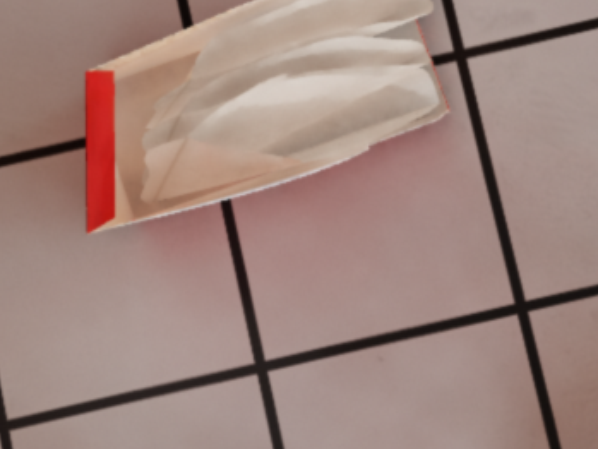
The actual distance between the surface at <312, 146> and the white coffee filter near <316, 113> is close to 0.046 m.
The actual distance between the surface at <374, 436> and the surface at <564, 74> is close to 0.155 m.
The actual distance between the surface at <122, 372> and the surface at <203, 268> is close to 0.050 m.
The actual distance between the surface at <593, 317> and the surface at <333, 201> is close to 0.107 m.
The camera is separated from the surface at <333, 201> by 0.758 m.
In camera coordinates, the white coffee filter near <316, 113> has a depth of 0.715 m.
